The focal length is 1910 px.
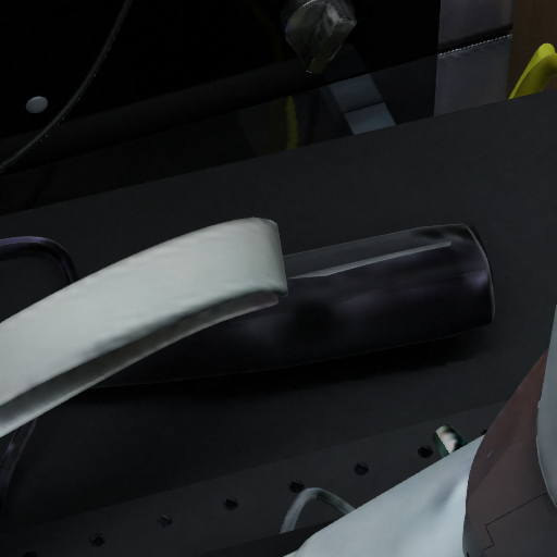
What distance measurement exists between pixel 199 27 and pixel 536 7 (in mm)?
224

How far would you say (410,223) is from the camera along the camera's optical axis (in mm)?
805

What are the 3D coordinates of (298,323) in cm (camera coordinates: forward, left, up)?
(73.0, -0.8, -1.7)

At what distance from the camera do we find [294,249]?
2.620 feet

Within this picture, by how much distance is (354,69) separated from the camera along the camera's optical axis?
1.019 meters

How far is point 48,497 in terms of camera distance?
0.729 meters

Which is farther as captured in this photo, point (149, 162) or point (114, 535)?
point (149, 162)

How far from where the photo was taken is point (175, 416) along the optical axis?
750mm

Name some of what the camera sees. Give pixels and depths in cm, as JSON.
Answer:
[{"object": "knob", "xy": [322, 38], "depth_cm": 95.2}]

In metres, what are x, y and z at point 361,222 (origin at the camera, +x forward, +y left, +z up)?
(0.807, -0.035, 0.024)

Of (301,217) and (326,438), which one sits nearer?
(326,438)

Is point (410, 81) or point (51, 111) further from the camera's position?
point (410, 81)

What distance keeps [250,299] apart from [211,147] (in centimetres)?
38.1

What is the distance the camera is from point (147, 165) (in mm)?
1021

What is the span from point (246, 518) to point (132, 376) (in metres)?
0.074

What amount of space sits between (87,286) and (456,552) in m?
0.160

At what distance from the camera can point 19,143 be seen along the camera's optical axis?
0.973 m

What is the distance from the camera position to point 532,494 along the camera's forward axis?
19.99 inches
